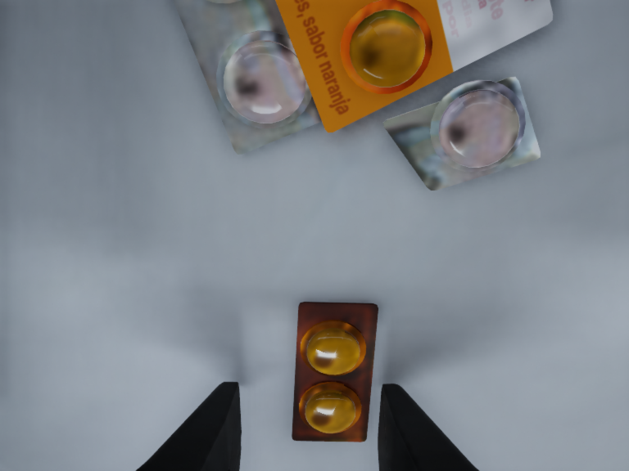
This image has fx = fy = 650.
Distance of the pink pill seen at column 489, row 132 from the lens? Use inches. 3.8 in.
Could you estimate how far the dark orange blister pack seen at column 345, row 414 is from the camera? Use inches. 4.8 in.
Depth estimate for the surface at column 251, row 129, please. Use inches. 3.9 in.
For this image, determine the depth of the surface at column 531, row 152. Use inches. 4.0 in.
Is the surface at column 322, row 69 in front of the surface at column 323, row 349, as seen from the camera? Yes.
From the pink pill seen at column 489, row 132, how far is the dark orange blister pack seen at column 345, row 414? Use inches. 2.3 in.
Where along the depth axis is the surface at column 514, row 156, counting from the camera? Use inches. 4.0 in.
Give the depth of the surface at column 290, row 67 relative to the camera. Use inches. 3.6 in.
